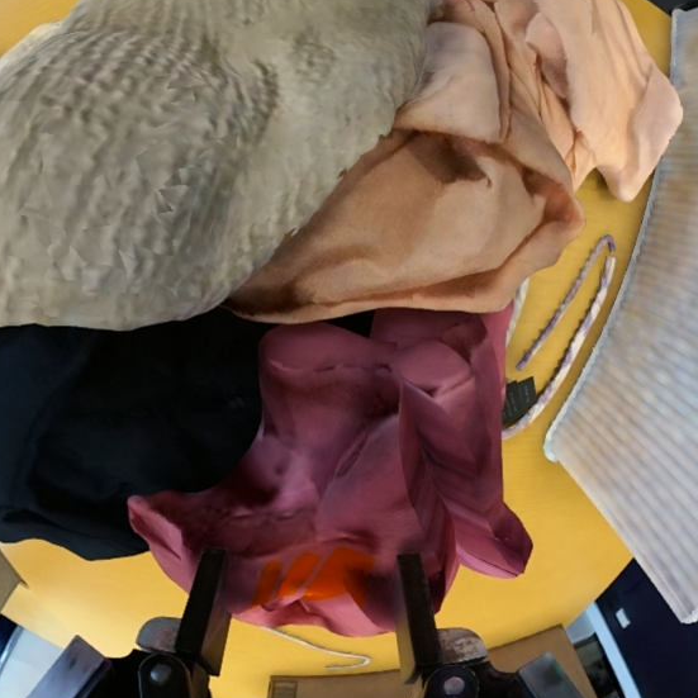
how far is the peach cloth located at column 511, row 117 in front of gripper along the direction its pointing Around 3.0 centimeters
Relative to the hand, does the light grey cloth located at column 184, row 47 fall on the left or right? Left
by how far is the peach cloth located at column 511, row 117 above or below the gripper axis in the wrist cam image Up: 13.1 centimeters
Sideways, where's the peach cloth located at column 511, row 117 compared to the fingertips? Right: 5.6 centimeters
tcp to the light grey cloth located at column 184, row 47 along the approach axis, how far Around 0.9 centimeters
